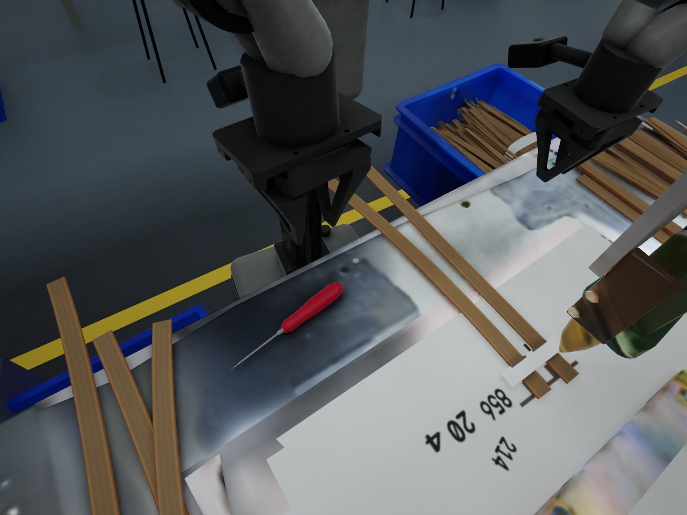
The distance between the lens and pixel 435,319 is 38 centimeters.
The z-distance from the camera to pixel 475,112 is 109 centimeters.
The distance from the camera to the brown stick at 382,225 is 44 centimeters.
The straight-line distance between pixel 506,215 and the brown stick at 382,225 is 16 centimeters.
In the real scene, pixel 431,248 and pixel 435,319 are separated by 9 centimeters, point to point.
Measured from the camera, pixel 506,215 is 46 centimeters away.
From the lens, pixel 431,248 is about 43 centimeters away.
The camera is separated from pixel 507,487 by 29 centimeters.
